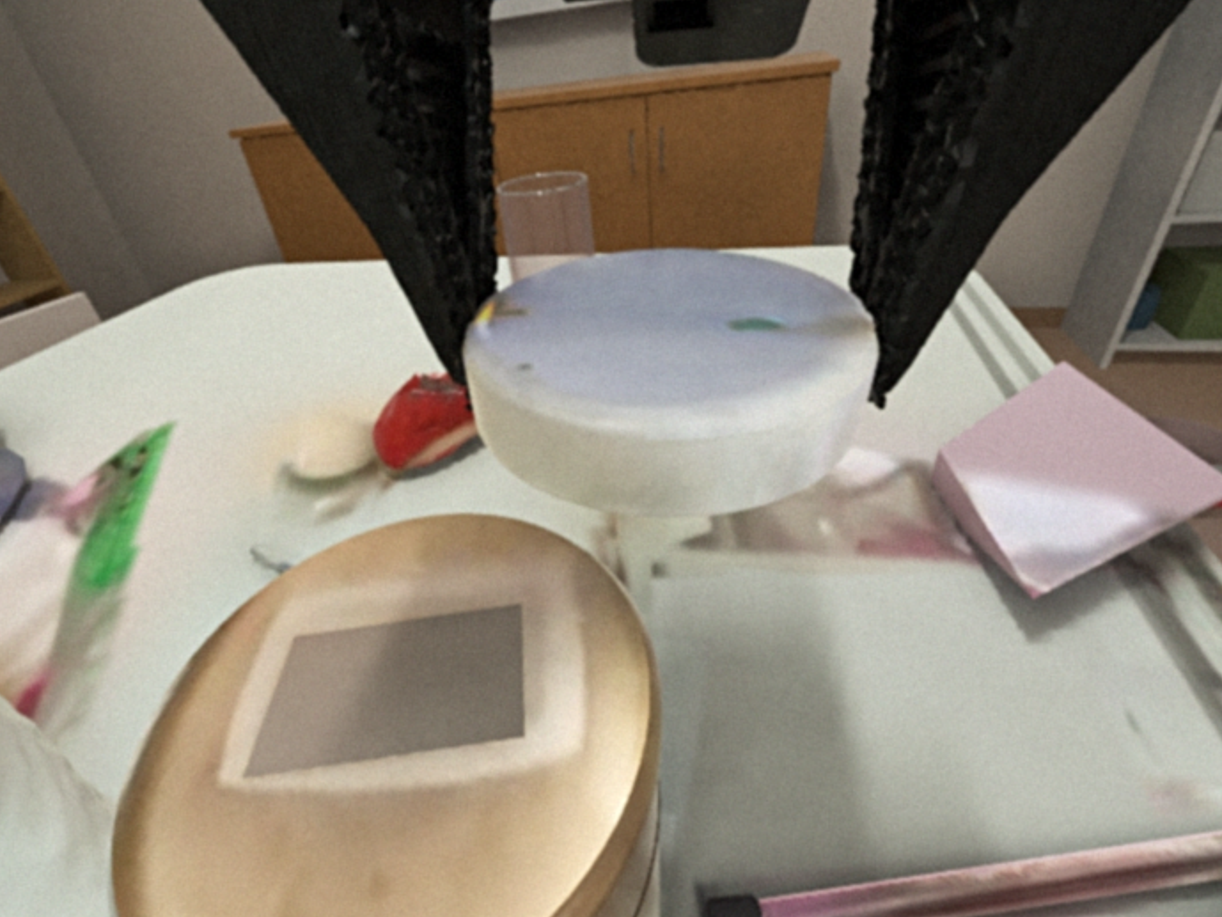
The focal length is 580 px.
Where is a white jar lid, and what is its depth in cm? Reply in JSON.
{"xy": [639, 346], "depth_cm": 8.9}
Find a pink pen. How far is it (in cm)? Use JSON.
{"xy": [1130, 861], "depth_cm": 13.5}
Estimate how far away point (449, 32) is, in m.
0.10
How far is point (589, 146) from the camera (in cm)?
163.3
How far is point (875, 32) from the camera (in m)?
0.10
